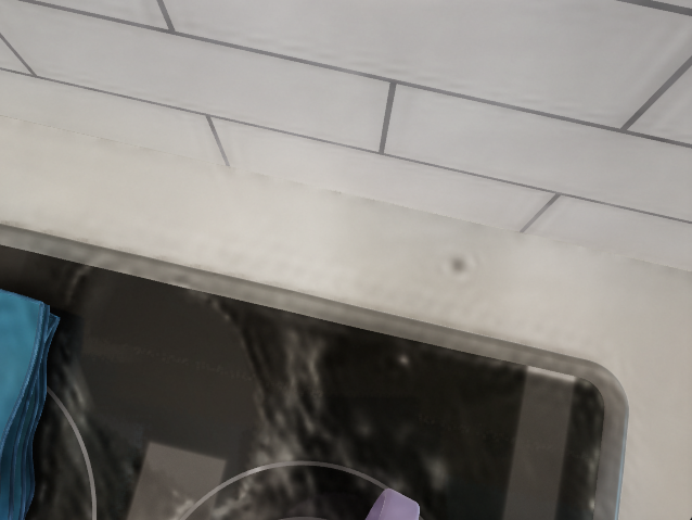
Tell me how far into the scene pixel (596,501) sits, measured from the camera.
approx. 176 mm

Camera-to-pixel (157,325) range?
approx. 186 mm

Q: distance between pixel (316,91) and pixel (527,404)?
approx. 108 mm

